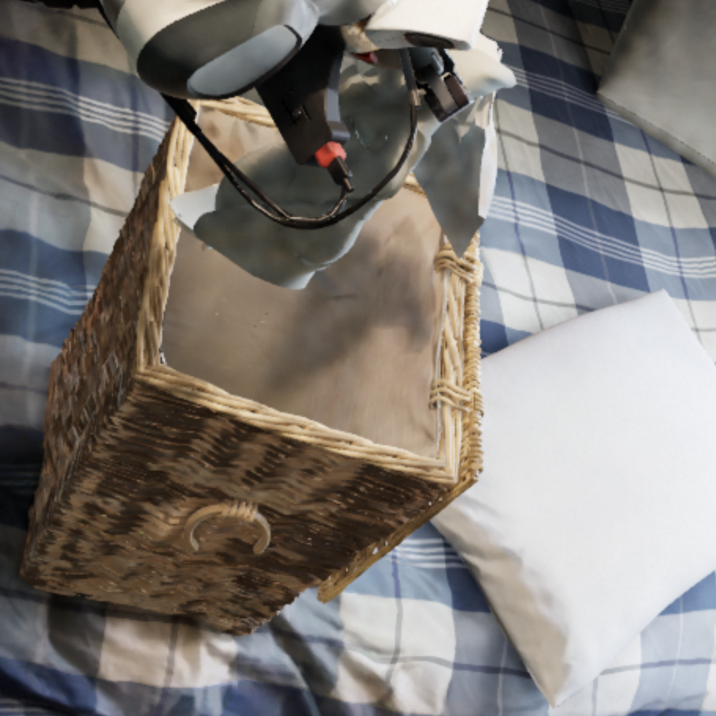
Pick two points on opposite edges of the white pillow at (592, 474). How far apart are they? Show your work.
Real size ~ 43.8 cm
Opposite edges: (509, 346), (674, 599)
Apparent size = sqrt((674 - 509)**2 + (599 - 346)**2) = 302 px
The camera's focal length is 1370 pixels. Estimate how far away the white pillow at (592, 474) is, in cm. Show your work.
Distance = focal length * real size / apparent size = 1370 * 43.8 / 302 = 198.7 cm
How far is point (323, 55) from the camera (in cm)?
91.6
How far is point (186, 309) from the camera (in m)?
1.600
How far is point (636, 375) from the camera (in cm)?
204.6
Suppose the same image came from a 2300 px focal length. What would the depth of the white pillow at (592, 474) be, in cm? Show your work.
Distance = focal length * real size / apparent size = 2300 * 43.8 / 302 = 333.6 cm
